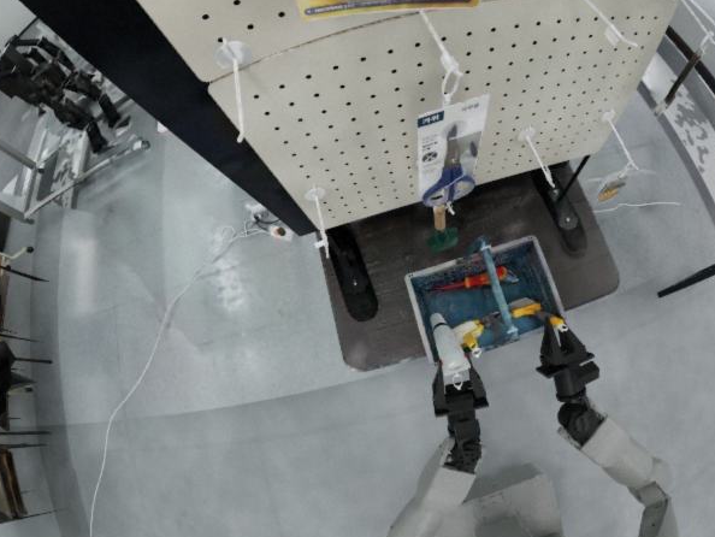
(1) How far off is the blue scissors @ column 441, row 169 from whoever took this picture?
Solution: 39.7 cm
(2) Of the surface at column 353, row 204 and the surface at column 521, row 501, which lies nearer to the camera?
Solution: the surface at column 353, row 204
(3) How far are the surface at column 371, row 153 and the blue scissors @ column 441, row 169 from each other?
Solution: 12.2 cm
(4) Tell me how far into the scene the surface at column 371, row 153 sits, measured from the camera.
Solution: 48.1 cm
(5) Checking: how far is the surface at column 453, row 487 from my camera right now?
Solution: 63.5 cm
